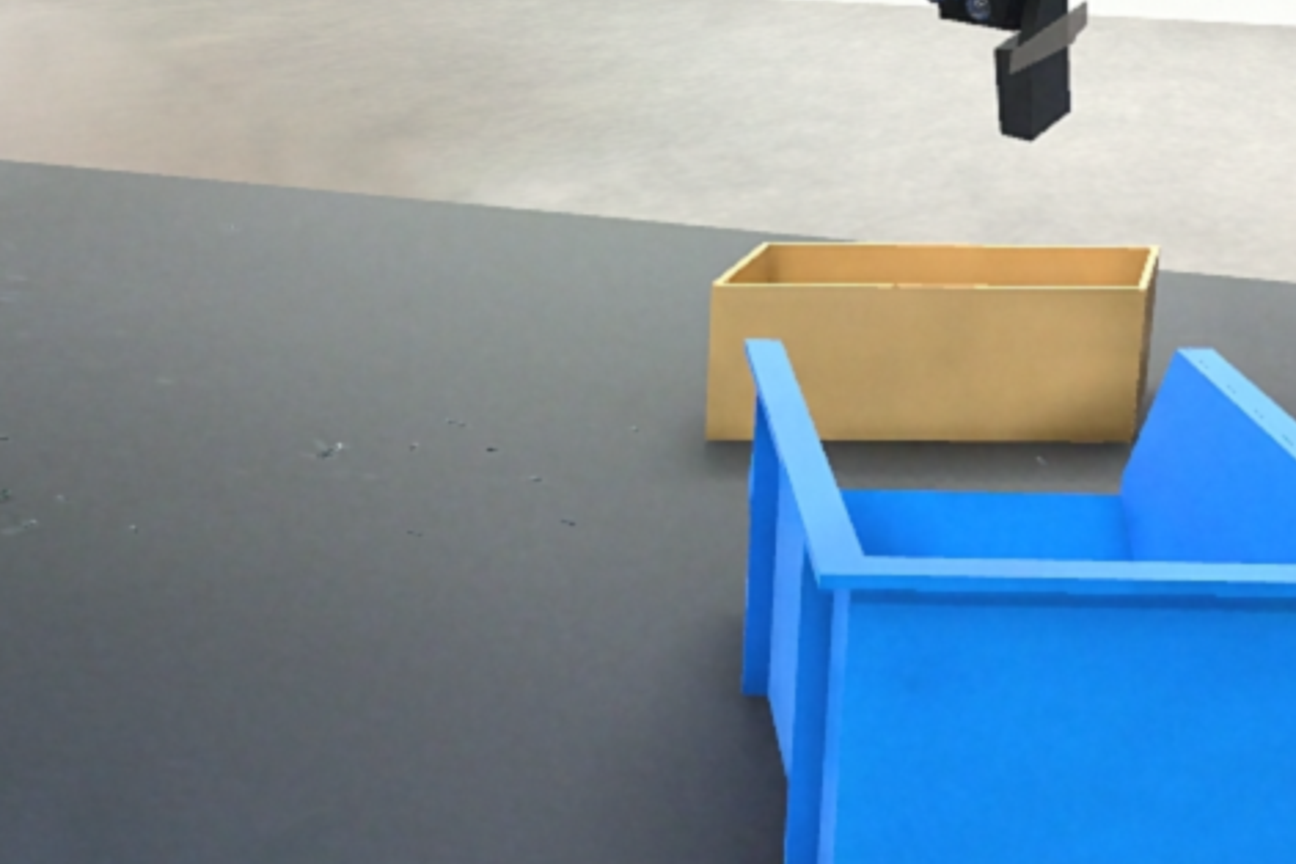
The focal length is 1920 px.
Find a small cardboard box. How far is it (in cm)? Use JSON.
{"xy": [1060, 348], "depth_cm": 62.3}
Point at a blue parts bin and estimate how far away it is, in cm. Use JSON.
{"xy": [997, 708], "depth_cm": 33.3}
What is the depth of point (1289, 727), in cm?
33.5
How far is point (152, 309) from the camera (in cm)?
76.3
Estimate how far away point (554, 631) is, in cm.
47.9
